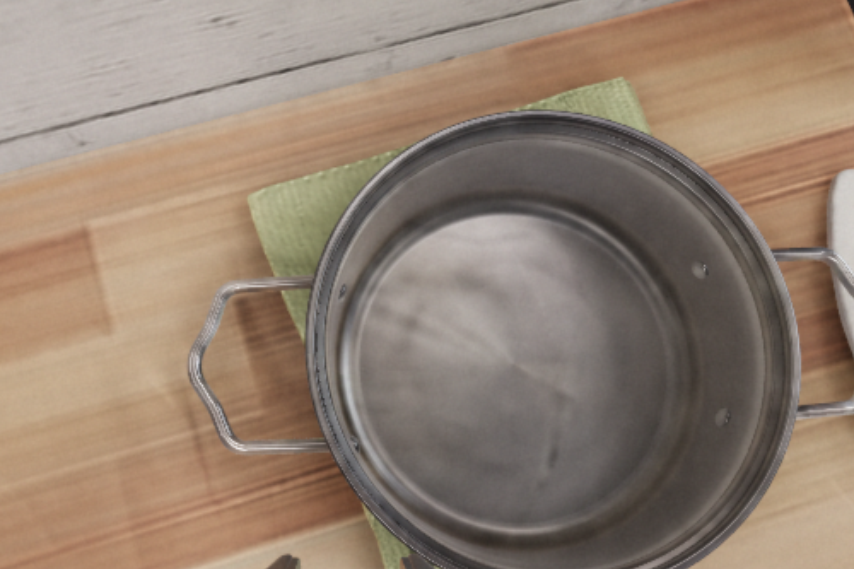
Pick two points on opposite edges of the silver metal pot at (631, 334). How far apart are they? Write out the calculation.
Physical size ≈ 10.0 cm
Edge pixels: (331, 231), (773, 479)
Apparent size = √((773 - 331)² + (479 - 231)²) = 507 px
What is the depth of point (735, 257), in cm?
14.2
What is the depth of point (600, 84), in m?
0.177
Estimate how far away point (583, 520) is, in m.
0.156
